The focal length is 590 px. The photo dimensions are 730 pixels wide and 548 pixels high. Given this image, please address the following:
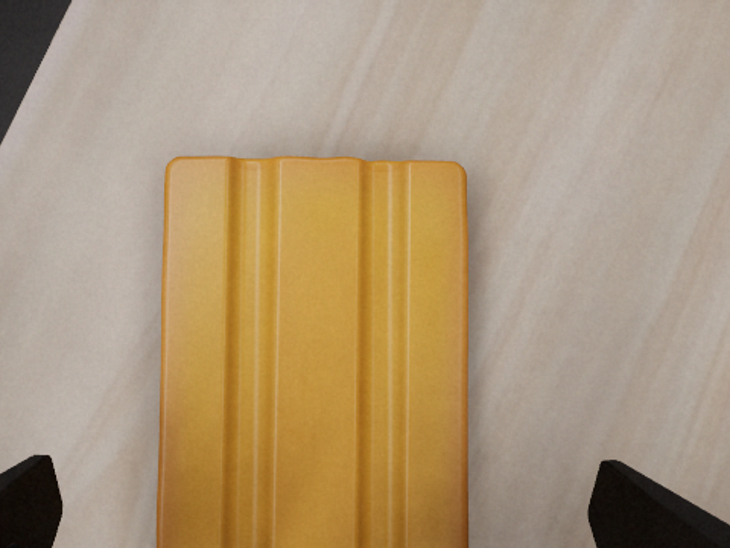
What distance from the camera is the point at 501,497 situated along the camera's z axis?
0.538 ft

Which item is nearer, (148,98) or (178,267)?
(178,267)

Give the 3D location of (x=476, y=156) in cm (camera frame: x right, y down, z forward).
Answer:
(3.1, -3.3, 16.8)

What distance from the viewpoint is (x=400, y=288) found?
0.137m

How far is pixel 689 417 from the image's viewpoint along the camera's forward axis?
0.559 ft

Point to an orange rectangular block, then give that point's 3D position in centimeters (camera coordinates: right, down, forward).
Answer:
(364,366), at (0.0, 2.1, 13.6)

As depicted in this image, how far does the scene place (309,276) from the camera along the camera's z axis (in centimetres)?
13.4

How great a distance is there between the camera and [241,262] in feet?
0.442

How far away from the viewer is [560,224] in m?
0.169

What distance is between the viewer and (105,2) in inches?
6.29

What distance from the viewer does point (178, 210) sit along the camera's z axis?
0.132 meters

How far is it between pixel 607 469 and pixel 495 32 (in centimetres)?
12.1

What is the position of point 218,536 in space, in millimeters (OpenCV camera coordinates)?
(-33, 58, 129)

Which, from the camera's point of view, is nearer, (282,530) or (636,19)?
(282,530)

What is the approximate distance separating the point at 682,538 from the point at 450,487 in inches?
2.21

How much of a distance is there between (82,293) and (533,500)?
0.445ft

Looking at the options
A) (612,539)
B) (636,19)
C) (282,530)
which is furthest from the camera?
(636,19)

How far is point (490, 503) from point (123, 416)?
10.3cm
